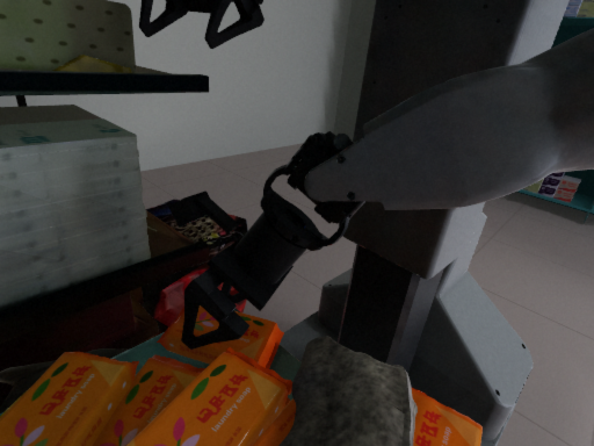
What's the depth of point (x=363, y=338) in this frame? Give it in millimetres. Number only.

642

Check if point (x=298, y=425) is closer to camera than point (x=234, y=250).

Yep

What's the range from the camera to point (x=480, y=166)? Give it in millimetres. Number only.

243

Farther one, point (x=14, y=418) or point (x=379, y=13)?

point (x=379, y=13)

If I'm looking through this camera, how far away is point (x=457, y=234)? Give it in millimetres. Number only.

508

